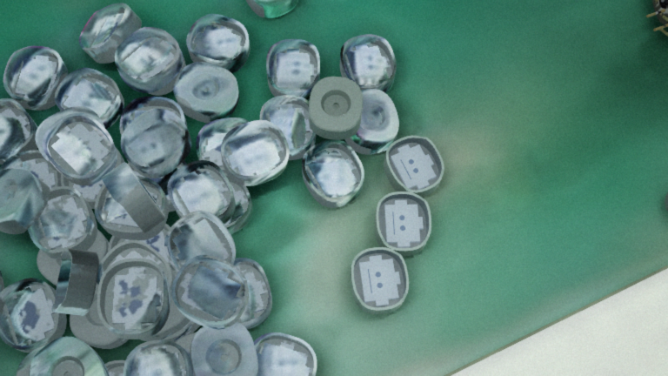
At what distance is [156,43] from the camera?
1.209 ft

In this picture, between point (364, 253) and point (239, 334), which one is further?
point (364, 253)

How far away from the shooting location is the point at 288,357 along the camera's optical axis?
32.7 centimetres

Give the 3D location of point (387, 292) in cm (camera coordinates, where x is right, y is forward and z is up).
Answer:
(2.4, 33.9, -4.7)

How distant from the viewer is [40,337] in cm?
32.8

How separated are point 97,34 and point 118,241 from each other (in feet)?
0.368

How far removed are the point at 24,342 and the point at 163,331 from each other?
6.6 cm

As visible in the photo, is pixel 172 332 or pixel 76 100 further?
pixel 76 100

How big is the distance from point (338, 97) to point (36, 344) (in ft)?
0.567

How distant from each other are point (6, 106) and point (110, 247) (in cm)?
9.4

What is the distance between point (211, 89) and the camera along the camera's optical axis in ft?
1.214

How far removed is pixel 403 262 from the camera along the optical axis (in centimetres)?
33.8

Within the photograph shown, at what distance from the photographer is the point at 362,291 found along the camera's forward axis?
0.341 metres

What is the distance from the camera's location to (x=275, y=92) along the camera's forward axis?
1.229 ft

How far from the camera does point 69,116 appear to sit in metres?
0.335

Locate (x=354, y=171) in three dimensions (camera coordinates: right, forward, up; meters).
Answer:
(0.010, 0.362, 0.008)

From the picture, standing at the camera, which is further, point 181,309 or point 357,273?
point 357,273
